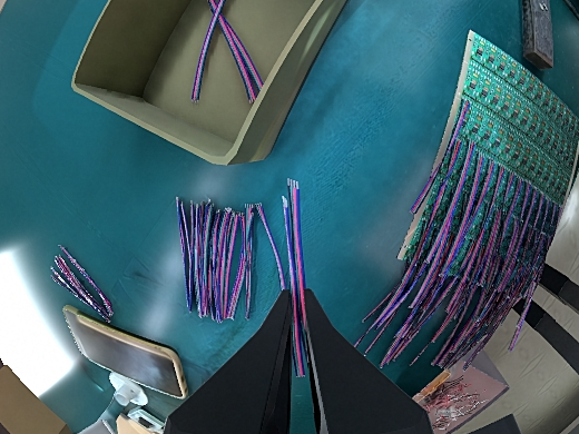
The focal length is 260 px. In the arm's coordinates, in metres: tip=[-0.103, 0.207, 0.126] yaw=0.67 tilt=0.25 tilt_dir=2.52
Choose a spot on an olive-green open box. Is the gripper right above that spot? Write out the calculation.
Olive-green open box: pixel (294, 3)
Spot straight below the gripper: (304, 239)
Gap right in the picture ≈ 0.002 m
Gap up in the picture ≈ 0.175 m
Picture right, in the arm's axes = (cos(yaw), sin(yaw)) = (cos(0.67), sin(0.67)) = (0.784, 0.621)
Picture up, in the arm's axes = (-sin(yaw), cos(yaw)) = (-0.621, 0.784)
Move = gap right × picture right + gap up × picture up = 0.002 × (0.784, 0.621) + 0.175 × (-0.621, 0.784) = (-0.107, 0.138) m
Target = tip + move = (-0.103, 0.207) + (-0.107, 0.138) = (-0.210, 0.345) m
Distance to move = √((-0.107)² + 0.138²) = 0.175 m
Lined up (within 0.02 m)? 0.175 ≥ 0.02, so no
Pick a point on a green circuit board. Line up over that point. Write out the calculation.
Green circuit board: pixel (506, 213)
Spot straight below the gripper: (304, 239)
Gap right in the picture ≈ 0.169 m
Gap up in the picture ≈ 0.014 m
Picture right, in the arm's axes = (cos(yaw), sin(yaw)) = (cos(0.67), sin(0.67)) = (0.784, 0.621)
Picture up, in the arm's axes = (-sin(yaw), cos(yaw)) = (-0.621, 0.784)
Move = gap right × picture right + gap up × picture up = 0.169 × (0.784, 0.621) + 0.014 × (-0.621, 0.784) = (0.124, 0.116) m
Target = tip + move = (-0.103, 0.207) + (0.124, 0.116) = (0.021, 0.323) m
Distance to move = √(0.124² + 0.116²) = 0.170 m
Lined up before the move (within 0.02 m)? 0.170 ≥ 0.02, so no
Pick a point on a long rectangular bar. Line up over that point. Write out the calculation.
Long rectangular bar: pixel (535, 41)
Spot straight below the gripper: (304, 239)
Gap right in the picture ≈ 0.202 m
Gap up in the picture ≈ 0.163 m
Picture right, in the arm's axes = (cos(yaw), sin(yaw)) = (cos(0.67), sin(0.67)) = (0.784, 0.621)
Picture up, in the arm's axes = (-sin(yaw), cos(yaw)) = (-0.621, 0.784)
Move = gap right × picture right + gap up × picture up = 0.202 × (0.784, 0.621) + 0.163 × (-0.621, 0.784) = (0.057, 0.253) m
Target = tip + move = (-0.103, 0.207) + (0.057, 0.253) = (-0.046, 0.460) m
Distance to move = √(0.057² + 0.253²) = 0.259 m
Lined up before the move (within 0.02 m)? 0.259 ≥ 0.02, so no
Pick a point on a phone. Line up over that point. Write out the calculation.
Phone: pixel (165, 374)
Spot straight below the gripper: (304, 239)
Gap right in the picture ≈ -0.161 m
Gap up in the picture ≈ -0.158 m
Picture right, in the arm's axes = (cos(yaw), sin(yaw)) = (cos(0.67), sin(0.67)) = (0.784, 0.621)
Picture up, in the arm's axes = (-sin(yaw), cos(yaw)) = (-0.621, 0.784)
Move = gap right × picture right + gap up × picture up = -0.161 × (0.784, 0.621) + (-0.158) × (-0.621, 0.784) = (-0.028, -0.224) m
Target = tip + move = (-0.103, 0.207) + (-0.028, -0.224) = (-0.131, -0.017) m
Distance to move = √((-0.028)² + (-0.224)²) = 0.226 m
Lined up before the move (within 0.02 m)? 0.226 ≥ 0.02, so no
